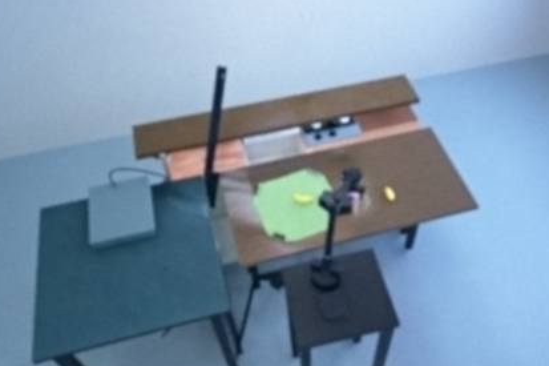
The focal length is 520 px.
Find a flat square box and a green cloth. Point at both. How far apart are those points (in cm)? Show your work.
Flat square box: at (125, 206), depth ≈ 192.4 cm
Green cloth: at (293, 225), depth ≈ 192.9 cm
Offset in the image plane ≈ 62.8 cm
Depth offset = 192.9 − 192.4 = 0.5 cm
Total distance = √(offset in the image plane² + depth offset²) = √(62.8² + 0.5²) = 62.8 cm
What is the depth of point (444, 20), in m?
3.302
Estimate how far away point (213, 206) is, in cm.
217.1
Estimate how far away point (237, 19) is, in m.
2.868
